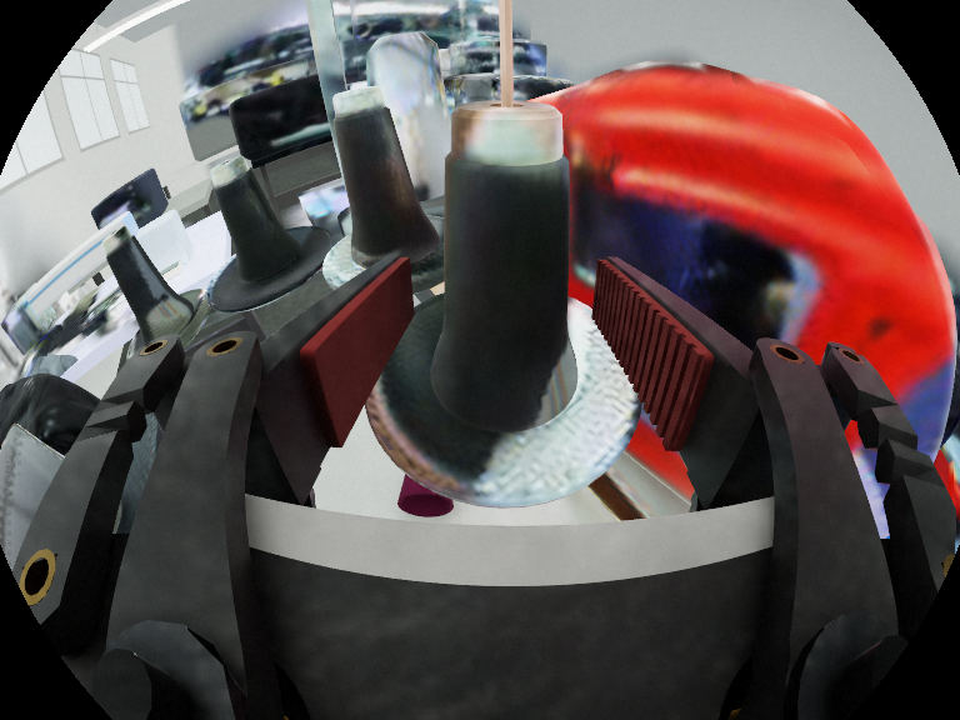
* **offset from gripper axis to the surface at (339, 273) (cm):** left by 10.6 / down by 1.9
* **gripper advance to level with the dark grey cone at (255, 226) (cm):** 12.6
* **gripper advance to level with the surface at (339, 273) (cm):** 9.5
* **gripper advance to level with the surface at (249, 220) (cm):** 12.2
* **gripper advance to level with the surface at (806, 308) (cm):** 0.9
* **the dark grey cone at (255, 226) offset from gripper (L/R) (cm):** left by 19.4
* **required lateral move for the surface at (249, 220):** left
